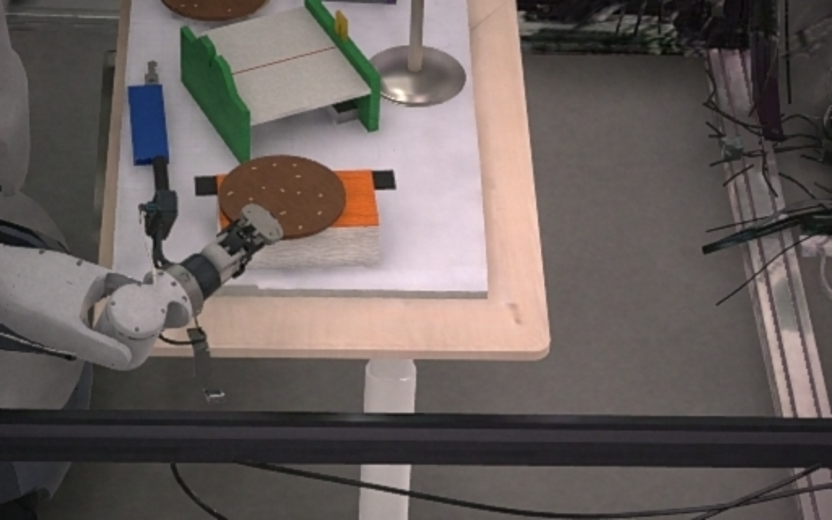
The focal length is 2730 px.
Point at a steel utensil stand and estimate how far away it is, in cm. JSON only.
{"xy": [424, 70], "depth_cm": 397.8}
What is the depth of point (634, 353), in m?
4.512
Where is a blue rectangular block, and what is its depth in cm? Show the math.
Position in the image: (147, 109)
Edge pixels: (130, 126), (165, 123)
Size in the image = sqrt((165 - 130)^2 + (126 - 123)^2) = 35 px
Physical size: about 5.0 cm
Distance from the camera = focal length * physical size / size in the image = 2730 * 5.0 / 35 = 390.0 cm
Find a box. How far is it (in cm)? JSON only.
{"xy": [345, 247], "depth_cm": 363.9}
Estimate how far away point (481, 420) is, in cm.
292.5
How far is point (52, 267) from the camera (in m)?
3.347
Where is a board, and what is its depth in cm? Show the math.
Position in the image: (231, 62)
Edge pixels: (193, 99), (365, 58)
Size in the image = sqrt((365 - 193)^2 + (99 - 58)^2) = 177 px
Physical size: about 25.7 cm
Distance from the camera = focal length * physical size / size in the image = 2730 * 25.7 / 177 = 396.4 cm
